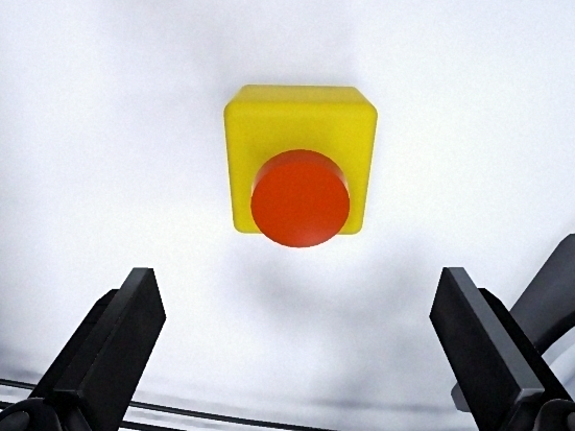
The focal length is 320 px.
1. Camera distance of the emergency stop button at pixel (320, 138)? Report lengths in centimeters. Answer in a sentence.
The emergency stop button at pixel (320, 138) sits about 14cm away.
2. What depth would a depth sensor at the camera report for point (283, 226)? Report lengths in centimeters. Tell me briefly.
Roughly 13cm.
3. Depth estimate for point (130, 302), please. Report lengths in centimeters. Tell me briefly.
About 9cm.
